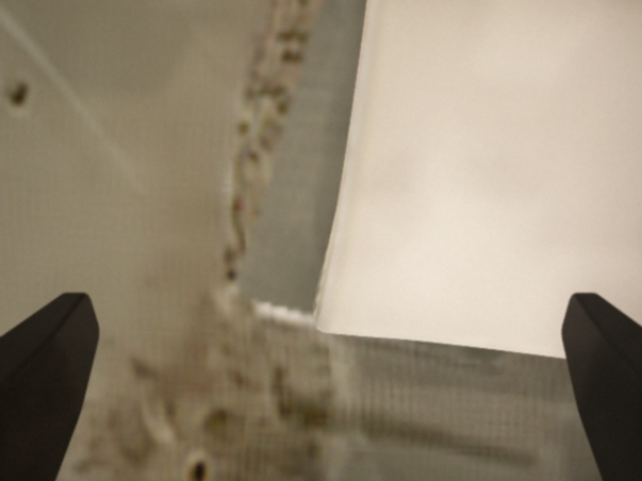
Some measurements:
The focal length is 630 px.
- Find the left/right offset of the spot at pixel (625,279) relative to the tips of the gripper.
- Right: 2.9 in.
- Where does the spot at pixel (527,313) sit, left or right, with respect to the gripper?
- Right.
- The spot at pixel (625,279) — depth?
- Approx. 6.2 in.
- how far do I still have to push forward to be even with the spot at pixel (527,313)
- Approx. 1.3 in.
